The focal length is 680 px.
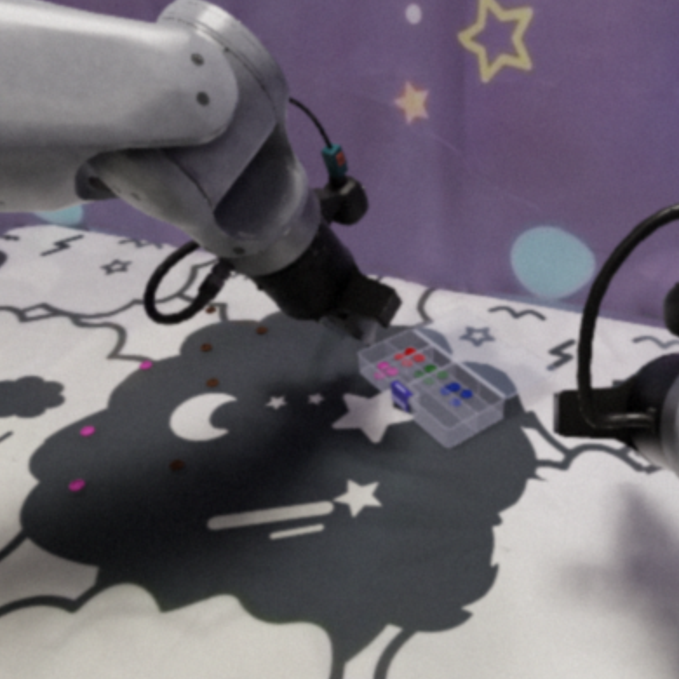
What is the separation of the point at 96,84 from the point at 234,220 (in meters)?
0.12

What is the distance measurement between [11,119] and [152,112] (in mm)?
57

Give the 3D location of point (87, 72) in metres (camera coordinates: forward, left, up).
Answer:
(0.327, 0.109, 0.117)

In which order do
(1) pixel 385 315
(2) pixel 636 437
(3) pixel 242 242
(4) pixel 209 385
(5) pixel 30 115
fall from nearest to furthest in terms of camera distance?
1. (5) pixel 30 115
2. (2) pixel 636 437
3. (3) pixel 242 242
4. (1) pixel 385 315
5. (4) pixel 209 385

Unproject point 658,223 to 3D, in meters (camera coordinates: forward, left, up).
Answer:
(0.295, -0.144, 0.053)

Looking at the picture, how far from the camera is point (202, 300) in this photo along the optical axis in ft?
1.44

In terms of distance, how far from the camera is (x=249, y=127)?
37.9cm

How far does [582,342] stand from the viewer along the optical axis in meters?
0.32

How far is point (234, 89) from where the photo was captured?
0.35 metres

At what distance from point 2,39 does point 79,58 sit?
29mm

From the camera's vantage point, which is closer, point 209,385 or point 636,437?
point 636,437

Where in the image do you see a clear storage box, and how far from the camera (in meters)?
(434, 342), 0.625 meters

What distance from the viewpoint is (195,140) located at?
13.58 inches

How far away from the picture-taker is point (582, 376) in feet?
1.05

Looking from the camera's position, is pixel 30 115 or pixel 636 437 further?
pixel 636 437

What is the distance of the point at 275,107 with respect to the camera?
1.284 feet

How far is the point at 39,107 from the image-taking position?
0.32 metres

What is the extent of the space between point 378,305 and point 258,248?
0.10 m
